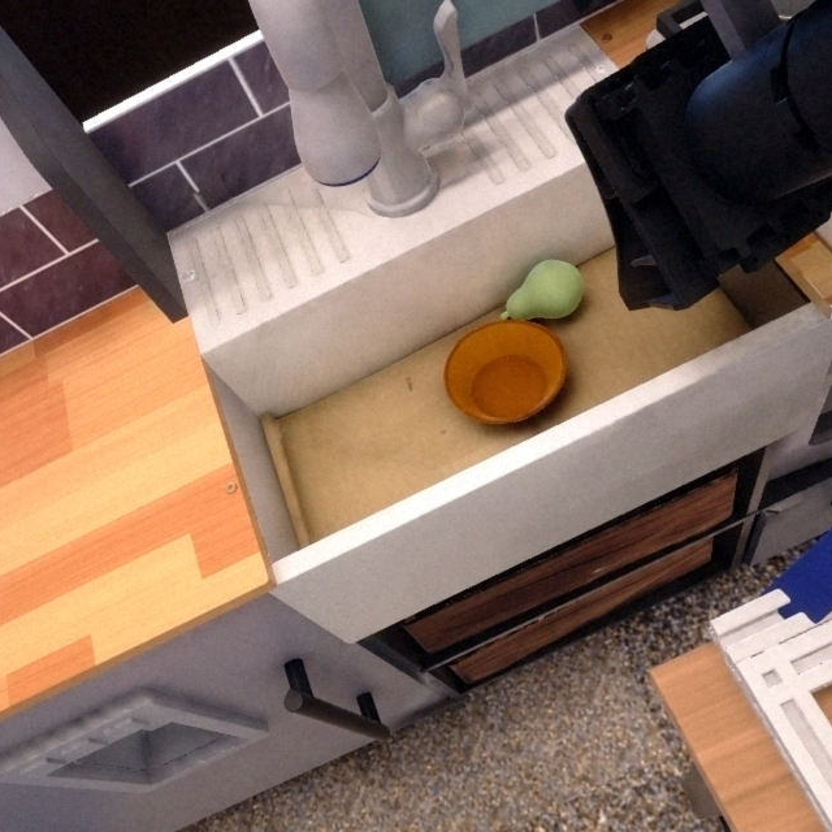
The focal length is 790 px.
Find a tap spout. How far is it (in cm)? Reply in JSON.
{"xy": [336, 124], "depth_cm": 31.5}
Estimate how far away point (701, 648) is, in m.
0.350
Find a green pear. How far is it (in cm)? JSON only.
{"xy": [559, 286], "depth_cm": 52.2}
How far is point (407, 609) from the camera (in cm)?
53.8
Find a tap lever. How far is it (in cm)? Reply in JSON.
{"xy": [441, 108], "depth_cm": 46.5}
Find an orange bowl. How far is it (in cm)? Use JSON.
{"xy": [534, 358], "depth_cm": 53.9}
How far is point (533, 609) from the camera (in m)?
0.719
